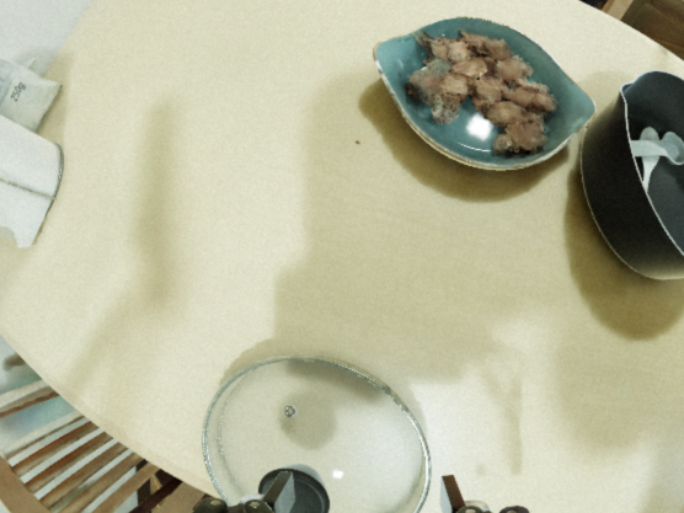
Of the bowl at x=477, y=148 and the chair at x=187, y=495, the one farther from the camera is the chair.
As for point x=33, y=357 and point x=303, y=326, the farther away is point x=33, y=357.
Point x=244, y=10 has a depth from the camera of 35 centimeters.
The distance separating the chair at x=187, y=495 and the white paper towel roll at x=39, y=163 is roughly 55 centimeters.
